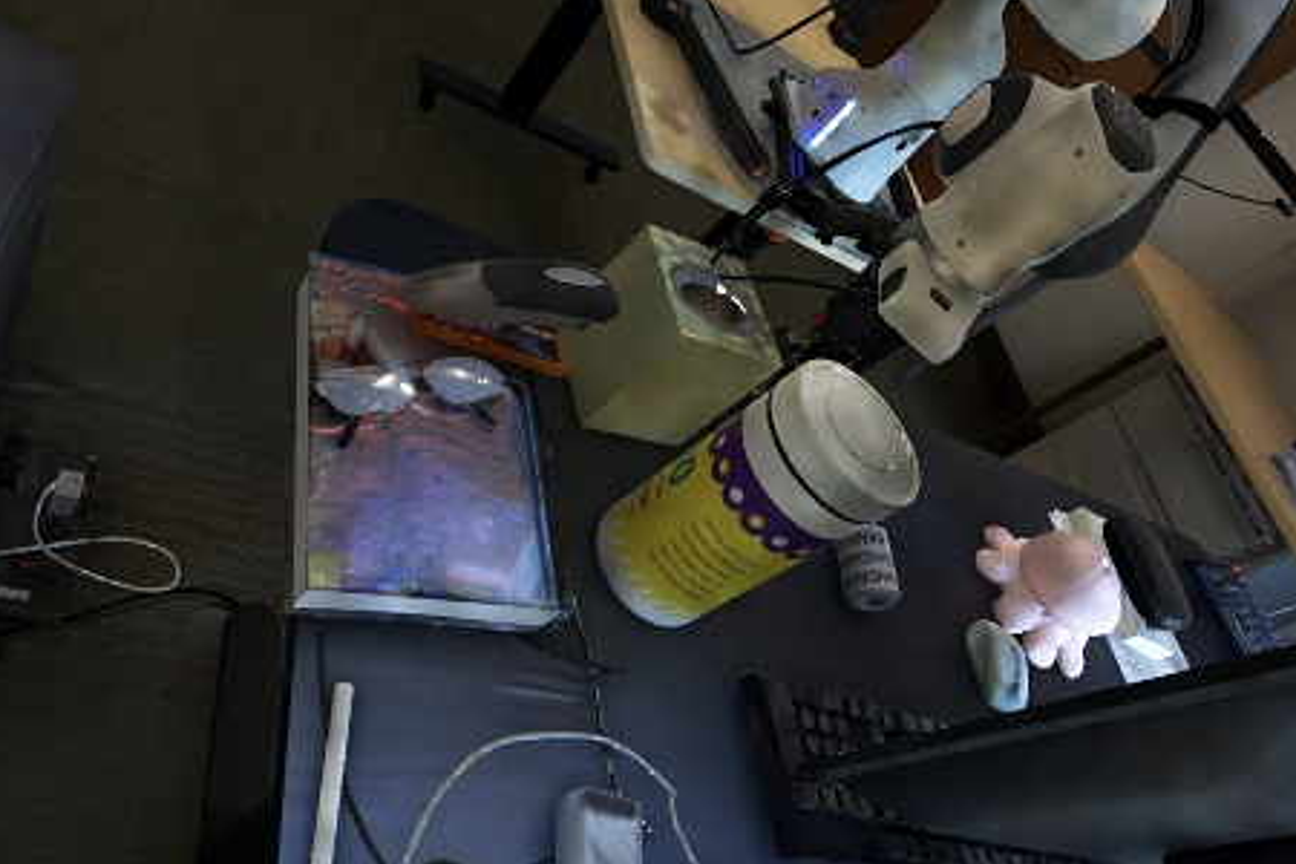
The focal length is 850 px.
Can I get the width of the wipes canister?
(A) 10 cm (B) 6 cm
(A)
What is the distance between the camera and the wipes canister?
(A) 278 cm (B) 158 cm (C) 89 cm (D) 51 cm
(D)
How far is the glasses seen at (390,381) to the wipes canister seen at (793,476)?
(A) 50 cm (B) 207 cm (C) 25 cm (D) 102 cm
(C)
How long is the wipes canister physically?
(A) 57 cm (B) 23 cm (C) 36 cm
(B)
